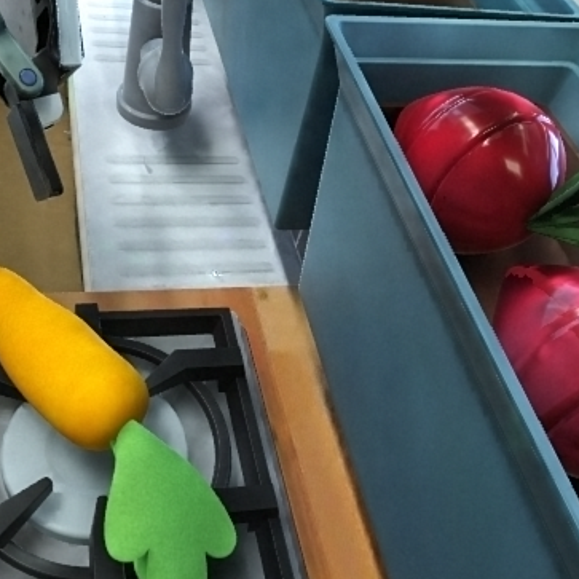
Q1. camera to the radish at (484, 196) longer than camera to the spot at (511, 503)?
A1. yes

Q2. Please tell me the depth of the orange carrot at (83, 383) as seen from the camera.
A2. The orange carrot at (83, 383) sits about 22.6 centimeters away.

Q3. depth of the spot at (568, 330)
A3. Its depth is about 16.7 centimeters.

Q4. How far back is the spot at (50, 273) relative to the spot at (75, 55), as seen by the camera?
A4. By about 20.2 centimeters.

